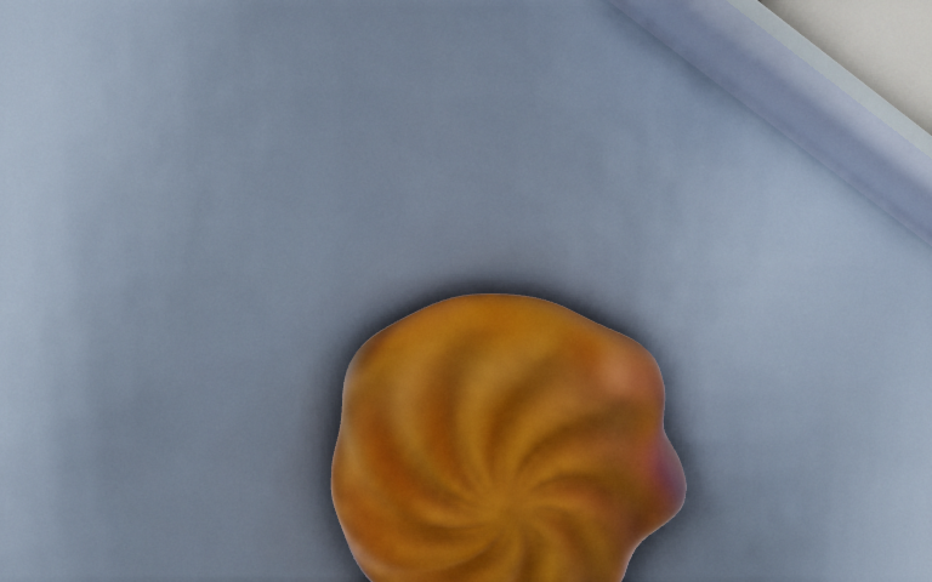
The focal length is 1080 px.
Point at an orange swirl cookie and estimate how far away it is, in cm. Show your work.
Location: (483, 424)
Endpoints: (337, 437), (667, 437)
Span in pixels = 667 - 337 = 330 px
True span ≈ 3.9 cm
Distance from the camera = focal length × true span / span in pixels = 1080 × 3.9 / 330 = 12.8 cm
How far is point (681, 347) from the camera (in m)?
0.13
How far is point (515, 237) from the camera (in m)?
0.13
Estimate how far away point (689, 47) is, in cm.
11.9
